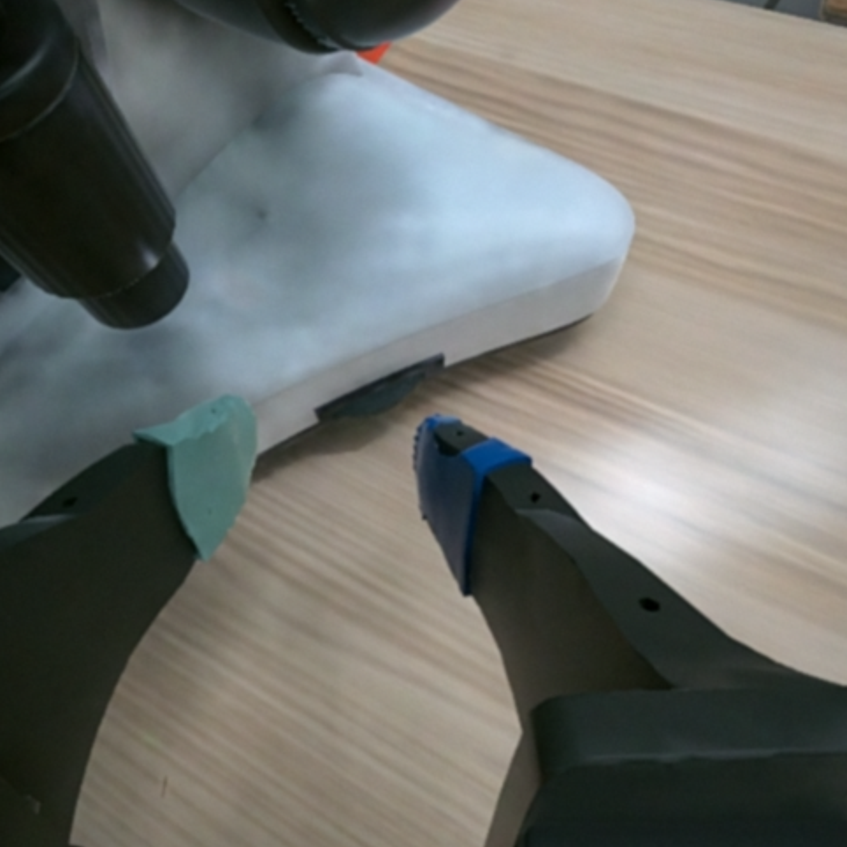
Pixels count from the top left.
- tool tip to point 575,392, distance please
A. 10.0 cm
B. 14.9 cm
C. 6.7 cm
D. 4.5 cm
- A
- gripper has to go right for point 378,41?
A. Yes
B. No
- A
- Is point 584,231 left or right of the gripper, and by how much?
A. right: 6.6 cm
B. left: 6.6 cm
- A
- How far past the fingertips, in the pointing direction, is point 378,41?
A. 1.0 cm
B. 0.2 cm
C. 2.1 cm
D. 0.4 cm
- C
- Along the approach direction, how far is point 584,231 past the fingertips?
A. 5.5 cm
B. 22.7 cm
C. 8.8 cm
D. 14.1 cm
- A
